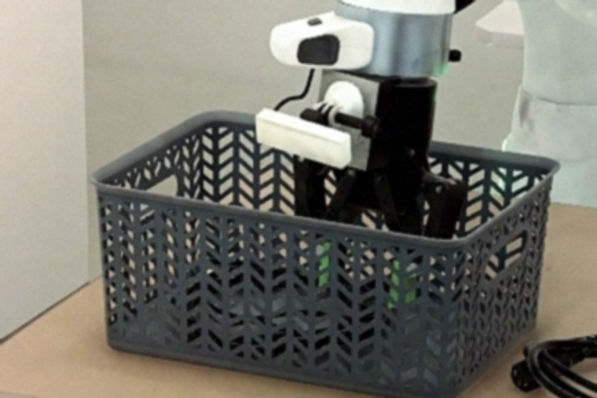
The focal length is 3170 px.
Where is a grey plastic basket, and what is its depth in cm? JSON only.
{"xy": [414, 344], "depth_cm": 240.6}
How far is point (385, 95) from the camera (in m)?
2.310
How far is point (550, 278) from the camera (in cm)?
258.0
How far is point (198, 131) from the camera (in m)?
2.516
